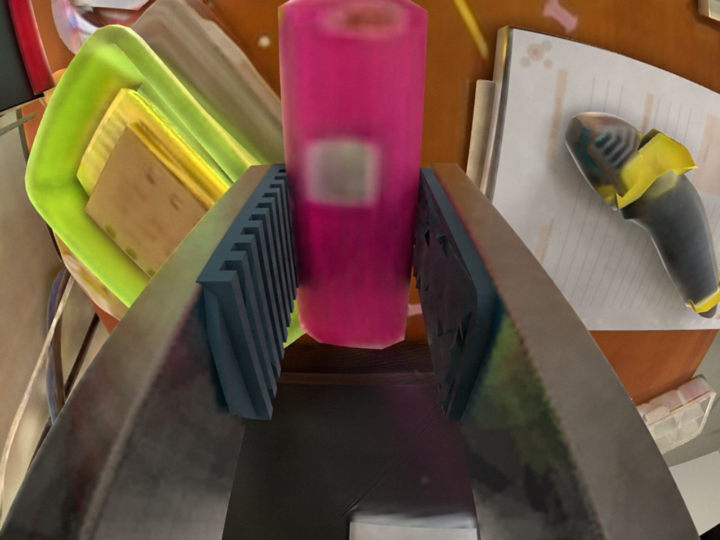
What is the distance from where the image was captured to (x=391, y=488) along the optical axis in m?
0.142

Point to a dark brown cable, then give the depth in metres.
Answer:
(83, 350), 0.251 metres

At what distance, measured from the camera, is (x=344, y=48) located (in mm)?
48

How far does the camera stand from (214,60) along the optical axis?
0.103 m

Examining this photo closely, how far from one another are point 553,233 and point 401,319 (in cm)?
11.9

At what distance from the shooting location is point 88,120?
10.1cm

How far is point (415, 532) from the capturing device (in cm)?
12.1

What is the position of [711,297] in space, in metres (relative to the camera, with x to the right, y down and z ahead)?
(0.197, 0.015, 0.141)

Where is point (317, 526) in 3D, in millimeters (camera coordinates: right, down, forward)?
(-18, 108, 129)

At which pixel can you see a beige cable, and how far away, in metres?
[54,321], 0.211 metres

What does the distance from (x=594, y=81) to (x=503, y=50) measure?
4.1cm

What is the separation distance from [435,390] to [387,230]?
5.70 inches

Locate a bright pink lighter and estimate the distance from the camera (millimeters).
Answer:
(337, 121), 54 millimeters

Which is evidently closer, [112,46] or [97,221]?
[112,46]

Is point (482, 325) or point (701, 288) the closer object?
point (482, 325)

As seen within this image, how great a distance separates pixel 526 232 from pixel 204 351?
158 mm

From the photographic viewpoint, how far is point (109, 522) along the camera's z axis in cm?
1.6

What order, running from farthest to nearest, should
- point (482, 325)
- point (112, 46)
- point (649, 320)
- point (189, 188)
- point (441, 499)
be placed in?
point (649, 320), point (441, 499), point (189, 188), point (112, 46), point (482, 325)

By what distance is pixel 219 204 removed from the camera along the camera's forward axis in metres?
0.053

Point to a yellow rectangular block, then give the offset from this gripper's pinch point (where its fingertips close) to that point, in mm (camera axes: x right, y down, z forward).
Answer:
(215, 188), offset (-48, -17, 41)

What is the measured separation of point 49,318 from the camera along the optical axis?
232 millimetres
